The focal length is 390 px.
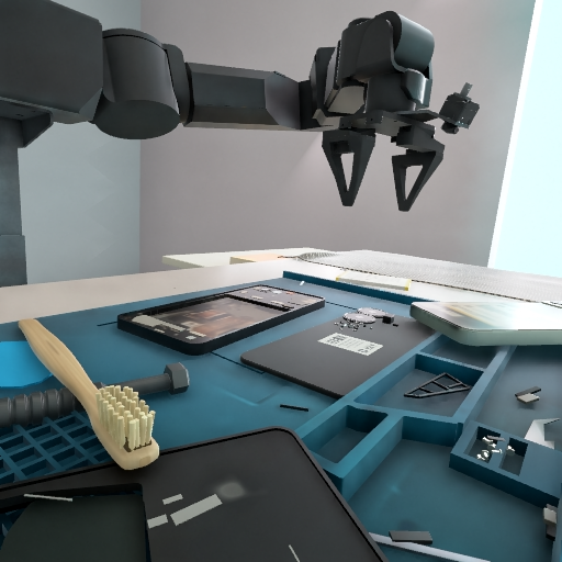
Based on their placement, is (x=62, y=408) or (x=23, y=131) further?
(x=23, y=131)

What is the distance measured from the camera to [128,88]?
51.8cm

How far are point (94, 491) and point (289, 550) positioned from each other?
53 mm

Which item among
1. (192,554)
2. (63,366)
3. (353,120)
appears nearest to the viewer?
(192,554)

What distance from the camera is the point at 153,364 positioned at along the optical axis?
200 millimetres

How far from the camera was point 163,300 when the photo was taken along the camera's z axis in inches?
12.77

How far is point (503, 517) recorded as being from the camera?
0.115 m

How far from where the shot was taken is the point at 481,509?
0.385 feet

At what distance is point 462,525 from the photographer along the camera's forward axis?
11.1cm

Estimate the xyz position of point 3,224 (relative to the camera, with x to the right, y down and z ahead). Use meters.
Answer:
(-0.394, -0.080, 0.551)

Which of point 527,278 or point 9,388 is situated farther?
point 527,278

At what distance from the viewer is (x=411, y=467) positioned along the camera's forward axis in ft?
0.442

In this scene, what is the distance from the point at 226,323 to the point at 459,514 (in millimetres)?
183

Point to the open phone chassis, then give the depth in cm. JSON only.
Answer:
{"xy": [189, 335], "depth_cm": 23.0}

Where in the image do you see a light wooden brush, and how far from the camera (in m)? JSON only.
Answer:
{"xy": [128, 433], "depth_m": 0.106}

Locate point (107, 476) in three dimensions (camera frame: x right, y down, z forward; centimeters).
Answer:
(-4.7, 5.3, 10.4)

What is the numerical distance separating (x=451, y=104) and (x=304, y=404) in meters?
0.348

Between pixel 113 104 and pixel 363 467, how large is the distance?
1.821 ft

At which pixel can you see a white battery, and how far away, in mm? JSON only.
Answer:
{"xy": [377, 282], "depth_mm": 475}

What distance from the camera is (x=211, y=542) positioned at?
0.087 meters
